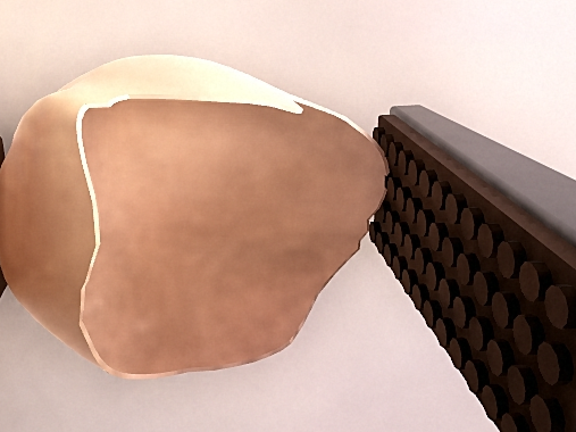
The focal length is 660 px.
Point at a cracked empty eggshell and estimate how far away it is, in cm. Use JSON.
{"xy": [141, 168], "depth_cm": 10.9}
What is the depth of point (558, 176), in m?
0.063
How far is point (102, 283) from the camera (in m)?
0.101
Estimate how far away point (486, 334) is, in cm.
6.1
